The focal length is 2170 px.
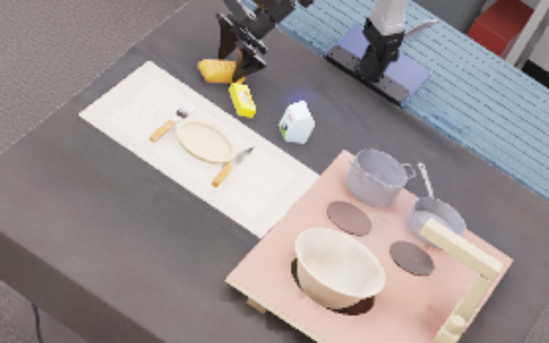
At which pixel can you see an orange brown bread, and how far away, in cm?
(217, 68), 454.8 cm

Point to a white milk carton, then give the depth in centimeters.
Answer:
(300, 129), 448.9 centimeters

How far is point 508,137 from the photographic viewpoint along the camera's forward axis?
16.176 feet

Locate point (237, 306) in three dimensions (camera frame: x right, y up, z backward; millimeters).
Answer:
(-69, -248, -3990)

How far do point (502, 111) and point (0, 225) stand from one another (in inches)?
60.53

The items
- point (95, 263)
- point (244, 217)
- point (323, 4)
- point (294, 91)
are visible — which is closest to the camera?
point (95, 263)

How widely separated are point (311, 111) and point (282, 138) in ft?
0.529

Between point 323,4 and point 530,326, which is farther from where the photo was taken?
point 323,4

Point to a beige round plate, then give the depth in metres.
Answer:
(193, 131), 4.365 metres

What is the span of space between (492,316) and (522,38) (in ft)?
7.155

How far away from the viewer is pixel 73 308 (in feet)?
12.670

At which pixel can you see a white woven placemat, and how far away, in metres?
(256, 176), 4.348 metres

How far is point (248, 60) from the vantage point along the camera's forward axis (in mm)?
4531

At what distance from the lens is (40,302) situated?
3880 mm

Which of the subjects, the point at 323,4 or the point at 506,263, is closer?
the point at 506,263

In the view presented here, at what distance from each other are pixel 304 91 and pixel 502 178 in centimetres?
48.1

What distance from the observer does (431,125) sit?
4841 mm

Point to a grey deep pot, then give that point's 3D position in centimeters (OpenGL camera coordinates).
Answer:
(374, 188), at (20.0, -3.3, -433.0)

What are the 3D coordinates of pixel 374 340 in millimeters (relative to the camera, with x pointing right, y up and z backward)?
(186, -311, -4018)

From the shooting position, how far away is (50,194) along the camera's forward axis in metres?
4.013

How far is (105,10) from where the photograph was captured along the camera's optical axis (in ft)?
20.414

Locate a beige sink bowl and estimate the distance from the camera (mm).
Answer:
(333, 257), 4157 mm

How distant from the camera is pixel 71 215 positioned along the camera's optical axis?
13.091 ft
